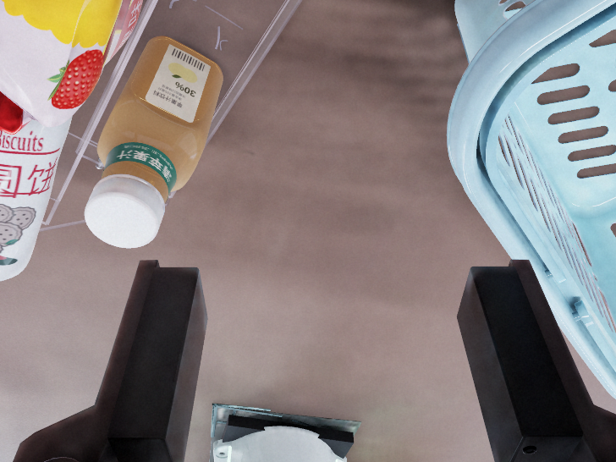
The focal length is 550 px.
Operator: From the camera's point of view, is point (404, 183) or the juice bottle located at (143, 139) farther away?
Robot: point (404, 183)
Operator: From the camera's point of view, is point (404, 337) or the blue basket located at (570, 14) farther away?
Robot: point (404, 337)
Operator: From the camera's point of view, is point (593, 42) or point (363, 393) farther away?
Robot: point (363, 393)
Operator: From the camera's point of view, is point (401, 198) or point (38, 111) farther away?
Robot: point (401, 198)
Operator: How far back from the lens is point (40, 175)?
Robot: 271 millimetres
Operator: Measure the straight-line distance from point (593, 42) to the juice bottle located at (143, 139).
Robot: 322 millimetres
